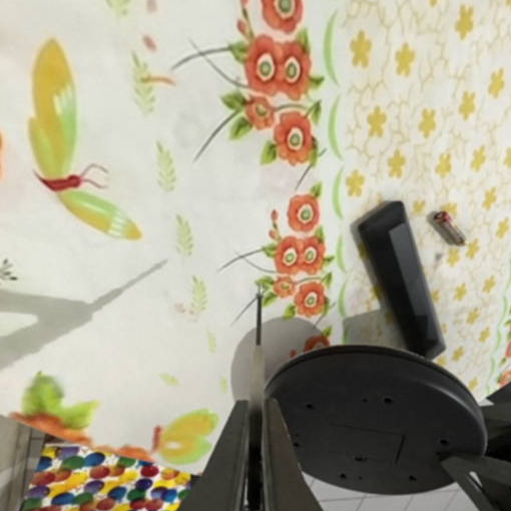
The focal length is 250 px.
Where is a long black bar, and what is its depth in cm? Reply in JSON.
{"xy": [405, 295], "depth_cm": 21.1}
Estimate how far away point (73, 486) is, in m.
0.50
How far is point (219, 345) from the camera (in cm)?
20.1
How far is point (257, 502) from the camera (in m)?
0.08
